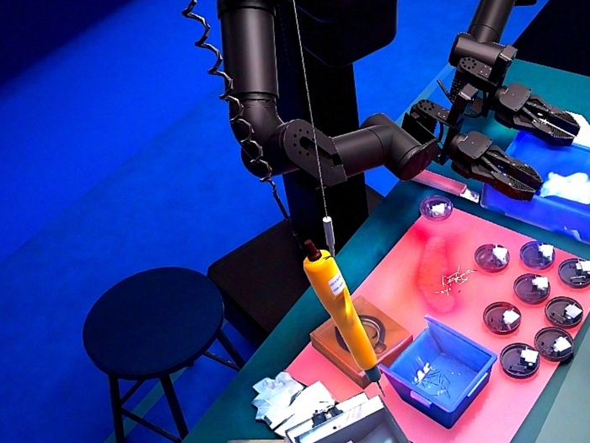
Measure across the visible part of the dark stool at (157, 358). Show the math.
Actual size ~ 29.4 cm
Edges: (108, 375), (225, 336)
Size in pixels = sqrt((225 - 108)**2 + (375 - 336)**2) = 123 px
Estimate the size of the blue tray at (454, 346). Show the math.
Actual size ~ 13.4 cm
Edges: (409, 404), (464, 335)
Size in pixels = sqrt((464 - 409)**2 + (404 - 335)**2) = 88 px
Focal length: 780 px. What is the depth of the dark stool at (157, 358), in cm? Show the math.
Distance = focal length * actual size / size in pixels = 780 * 29.4 / 123 = 186.4 cm
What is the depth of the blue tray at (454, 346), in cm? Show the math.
Distance = focal length * actual size / size in pixels = 780 * 13.4 / 88 = 118.8 cm
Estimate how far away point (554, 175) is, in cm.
151.3
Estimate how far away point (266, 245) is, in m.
2.24
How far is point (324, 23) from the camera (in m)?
1.43
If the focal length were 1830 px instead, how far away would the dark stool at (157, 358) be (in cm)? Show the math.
Distance = focal length * actual size / size in pixels = 1830 * 29.4 / 123 = 437.4 cm
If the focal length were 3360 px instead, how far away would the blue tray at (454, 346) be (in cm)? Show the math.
Distance = focal length * actual size / size in pixels = 3360 * 13.4 / 88 = 511.6 cm
